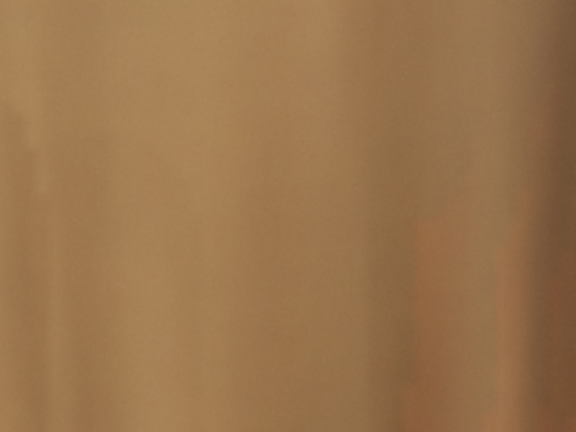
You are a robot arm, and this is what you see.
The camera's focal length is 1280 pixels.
What's the camera's distance to the spot at (441, 257)? Reply in plain English.
=> From where the picture was taken, the spot at (441, 257) is about 0.06 metres away.
What's the camera's distance to the spot at (383, 416)? Reply in plain English.
=> From where the picture was taken, the spot at (383, 416) is about 0.06 metres away.
What's the camera's distance to the spot at (40, 387)? Reply in plain English.
=> From where the picture was taken, the spot at (40, 387) is about 0.06 metres away.
What's the camera's distance to the spot at (358, 261)? Reply in plain English.
=> From where the picture was taken, the spot at (358, 261) is about 0.06 metres away.
